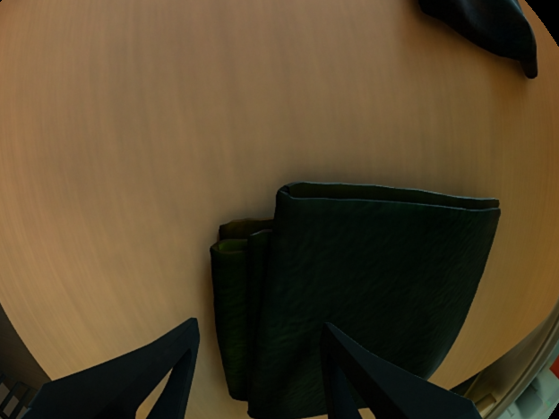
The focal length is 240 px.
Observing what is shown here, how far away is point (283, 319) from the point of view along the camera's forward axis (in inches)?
4.09

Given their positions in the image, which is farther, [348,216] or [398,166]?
[398,166]

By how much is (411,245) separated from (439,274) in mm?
31

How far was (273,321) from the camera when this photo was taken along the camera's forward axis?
0.10 metres

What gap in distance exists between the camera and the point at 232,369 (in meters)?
0.12

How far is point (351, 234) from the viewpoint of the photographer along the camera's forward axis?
96 mm

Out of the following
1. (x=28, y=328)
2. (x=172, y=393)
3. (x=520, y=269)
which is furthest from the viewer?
(x=520, y=269)

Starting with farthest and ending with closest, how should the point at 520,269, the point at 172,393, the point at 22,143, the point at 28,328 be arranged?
the point at 520,269, the point at 28,328, the point at 22,143, the point at 172,393

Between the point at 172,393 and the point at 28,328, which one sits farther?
the point at 28,328

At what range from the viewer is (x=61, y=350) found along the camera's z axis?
0.13 meters

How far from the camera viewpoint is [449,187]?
4.96 inches

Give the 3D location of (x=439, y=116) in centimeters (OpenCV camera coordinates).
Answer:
(9.7, -5.7, 11.4)

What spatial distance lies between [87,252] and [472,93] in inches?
10.78

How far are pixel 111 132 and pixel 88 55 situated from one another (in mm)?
55

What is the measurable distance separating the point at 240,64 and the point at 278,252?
90 millimetres

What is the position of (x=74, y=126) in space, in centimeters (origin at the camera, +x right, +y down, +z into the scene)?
(-11.5, -5.0, 9.4)

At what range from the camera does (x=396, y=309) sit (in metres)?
0.11

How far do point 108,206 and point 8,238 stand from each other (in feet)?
0.42

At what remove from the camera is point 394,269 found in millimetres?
101

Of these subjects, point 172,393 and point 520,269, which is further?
point 520,269

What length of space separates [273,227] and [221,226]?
0.100 ft

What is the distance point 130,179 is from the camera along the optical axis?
106 millimetres

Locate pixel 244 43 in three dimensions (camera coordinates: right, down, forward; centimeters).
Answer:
(-1.6, -8.2, 9.6)
